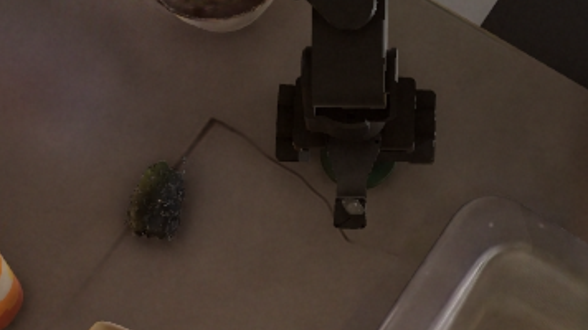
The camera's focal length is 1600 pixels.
The dark steel wool scrubber at <162, 183> is at a depth of 1.4 metres.
Taking depth into account, the dark steel wool scrubber at <162, 183> and point <517, 150> are 0.3 metres apart.
The vector from the bowl at <217, 23> to point <481, 276> has a length of 0.3 metres.
